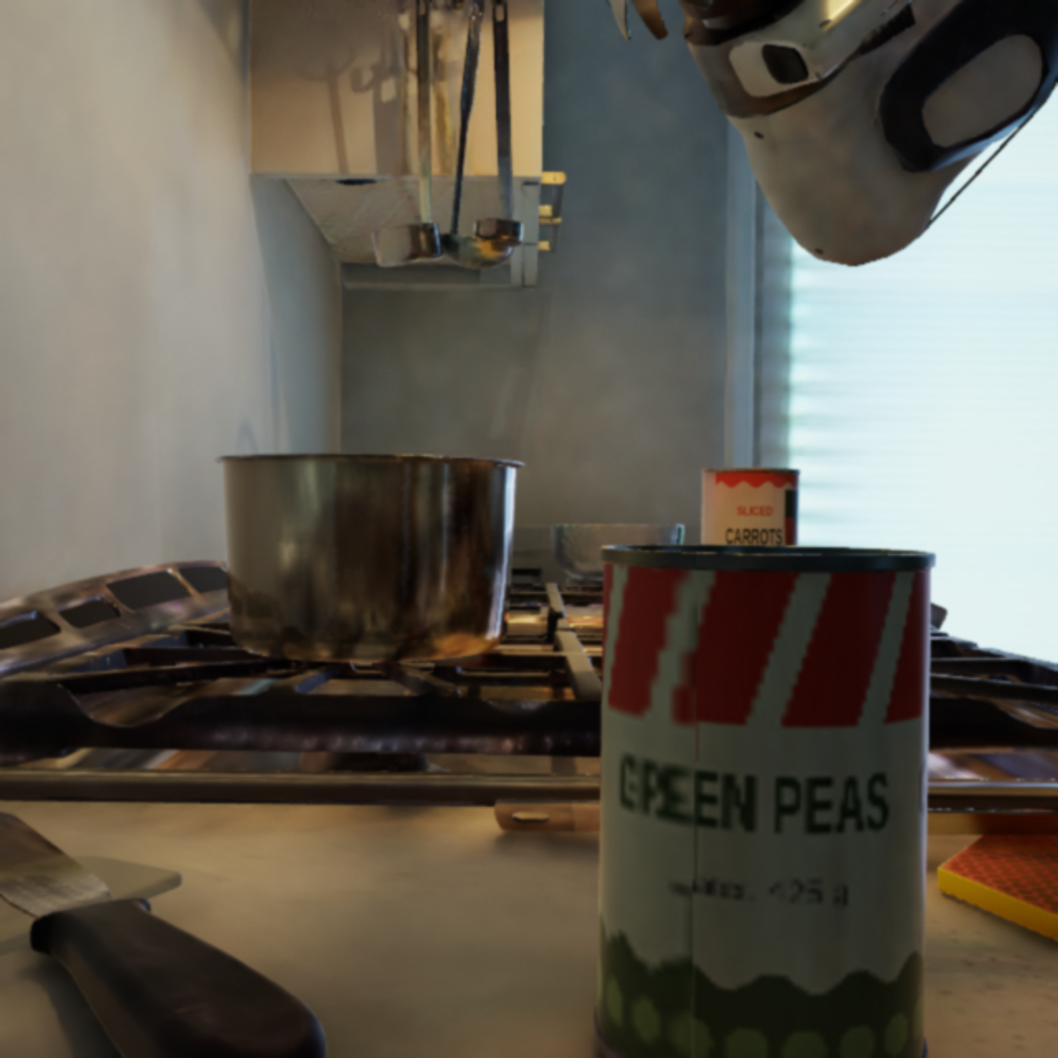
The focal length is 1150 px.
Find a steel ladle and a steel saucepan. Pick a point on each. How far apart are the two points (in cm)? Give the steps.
Steel ladle: pixel (420, 243), depth ~ 117.9 cm
Steel saucepan: pixel (372, 567), depth ~ 56.4 cm
Difference across the image ~ 31.3 cm
Depth difference = 117.9 - 56.4 = 61.5 cm
Straight-line distance = sqrt(difference across the image**2 + depth difference**2) = sqrt(31.3**2 + 61.5**2) = 69.0 cm
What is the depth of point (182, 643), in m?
0.725
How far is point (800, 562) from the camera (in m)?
0.228
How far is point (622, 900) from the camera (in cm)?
25.0
